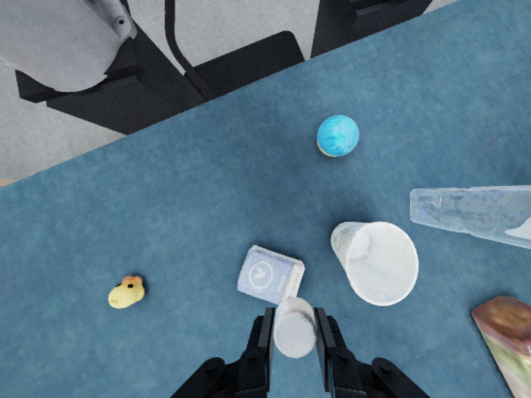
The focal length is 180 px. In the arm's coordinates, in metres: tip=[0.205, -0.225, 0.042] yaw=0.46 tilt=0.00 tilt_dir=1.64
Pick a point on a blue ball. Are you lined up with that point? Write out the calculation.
Blue ball: pixel (344, 139)
Spot straight below the gripper: (291, 268)
Error right in the image ≈ 0.061 m
Error up in the image ≈ 0.154 m
Image right, in the arm's axes = (cos(yaw), sin(yaw)) = (cos(0.46), sin(0.46)) = (0.896, 0.444)
Image up, in the arm's axes = (-sin(yaw), cos(yaw)) = (-0.444, 0.896)
Move = error right * image right + error up * image up = 0.061 * (0.896, 0.444) + 0.154 * (-0.444, 0.896) = (-0.014, 0.165) m
Target = tip + move = (0.205, -0.225) + (-0.014, 0.165) = (0.191, -0.060) m
Distance to move = sqrt((-0.014)^2 + 0.165^2) = 0.166 m
Lined up (within 0.02 m)? 0.166 >= 0.02, so no
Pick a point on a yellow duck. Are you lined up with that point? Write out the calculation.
Yellow duck: pixel (126, 294)
Spot straight below the gripper: (291, 268)
Error right in the image ≈ -0.202 m
Error up in the image ≈ -0.030 m
Image right, in the arm's axes = (cos(yaw), sin(yaw)) = (cos(0.46), sin(0.46)) = (0.896, 0.444)
Image up, in the arm's axes = (-sin(yaw), cos(yaw)) = (-0.444, 0.896)
Move = error right * image right + error up * image up = -0.202 * (0.896, 0.444) + (-0.030) * (-0.444, 0.896) = (-0.168, -0.117) m
Target = tip + move = (0.205, -0.225) + (-0.168, -0.117) = (0.037, -0.342) m
Distance to move = sqrt((-0.168)^2 + (-0.117)^2) = 0.205 m
Lined up (within 0.02 m)? 0.205 >= 0.02, so no
